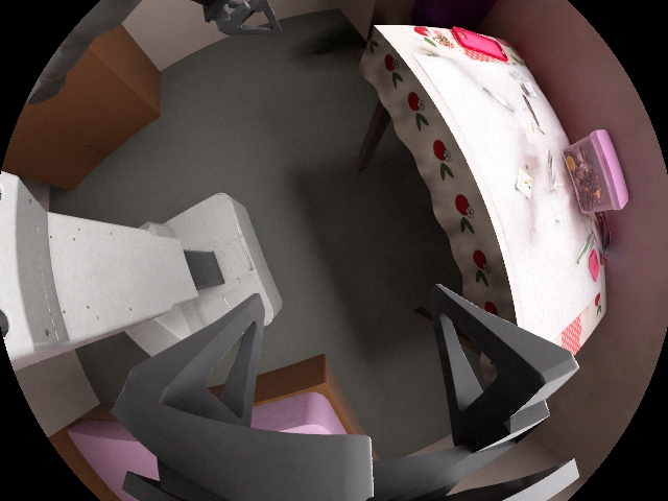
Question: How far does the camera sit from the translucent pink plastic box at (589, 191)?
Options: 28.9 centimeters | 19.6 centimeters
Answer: 28.9 centimeters

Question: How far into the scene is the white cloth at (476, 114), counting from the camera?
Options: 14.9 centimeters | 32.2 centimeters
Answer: 32.2 centimeters

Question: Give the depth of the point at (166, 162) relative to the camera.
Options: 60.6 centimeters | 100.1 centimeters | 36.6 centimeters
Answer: 100.1 centimeters

